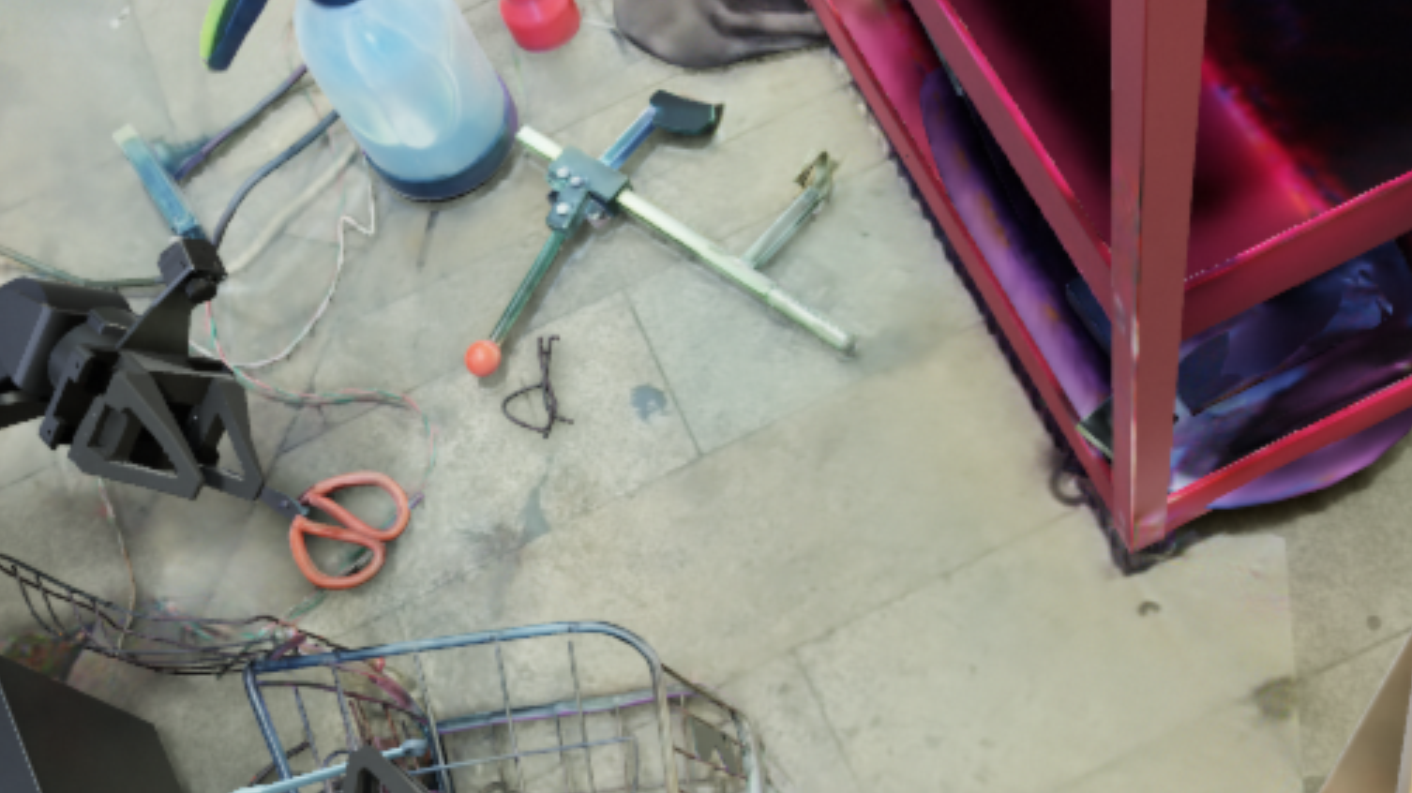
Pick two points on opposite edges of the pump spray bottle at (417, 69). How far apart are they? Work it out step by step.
Actual size ≈ 14.1 cm
Endpoints: (340, 117), (473, 36)
Size in the image = sqrt((473 - 340)^2 + (117 - 36)^2) = 156 px
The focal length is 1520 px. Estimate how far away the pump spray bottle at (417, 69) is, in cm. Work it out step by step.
Distance = focal length * actual size / size in the image = 1520 * 14.1 / 156 = 137.4 cm
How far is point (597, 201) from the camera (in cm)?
143.1
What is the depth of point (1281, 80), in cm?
95.5
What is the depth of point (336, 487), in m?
1.38
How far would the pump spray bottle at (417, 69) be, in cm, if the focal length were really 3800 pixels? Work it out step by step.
Distance = focal length * actual size / size in the image = 3800 * 14.1 / 156 = 343.5 cm
